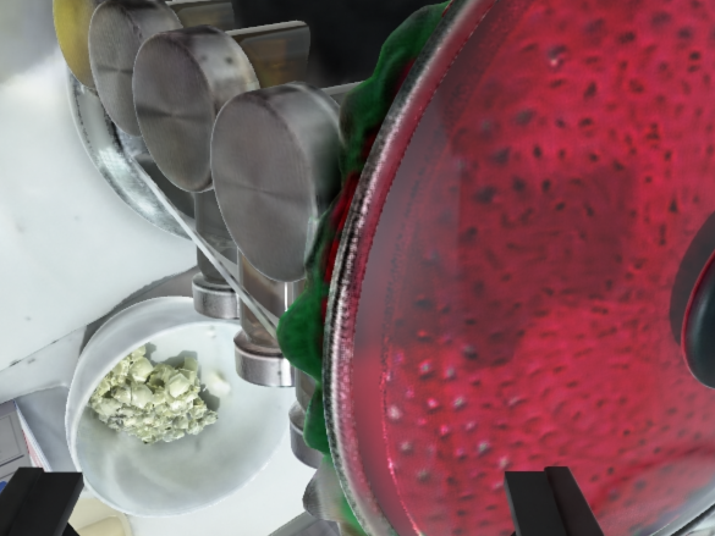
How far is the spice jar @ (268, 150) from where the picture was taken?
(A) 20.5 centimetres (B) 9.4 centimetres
A

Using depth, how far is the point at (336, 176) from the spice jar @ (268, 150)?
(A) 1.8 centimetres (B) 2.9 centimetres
A

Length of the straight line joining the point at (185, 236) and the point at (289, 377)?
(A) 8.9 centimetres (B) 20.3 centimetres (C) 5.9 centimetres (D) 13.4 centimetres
D

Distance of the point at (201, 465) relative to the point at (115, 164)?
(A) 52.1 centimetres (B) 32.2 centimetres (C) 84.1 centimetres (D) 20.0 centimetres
D

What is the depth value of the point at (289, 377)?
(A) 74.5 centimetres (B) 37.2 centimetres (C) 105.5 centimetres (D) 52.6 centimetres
B

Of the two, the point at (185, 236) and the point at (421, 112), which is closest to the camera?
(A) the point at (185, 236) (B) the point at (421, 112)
B

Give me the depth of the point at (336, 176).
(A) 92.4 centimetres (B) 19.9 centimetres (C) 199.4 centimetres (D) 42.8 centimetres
B

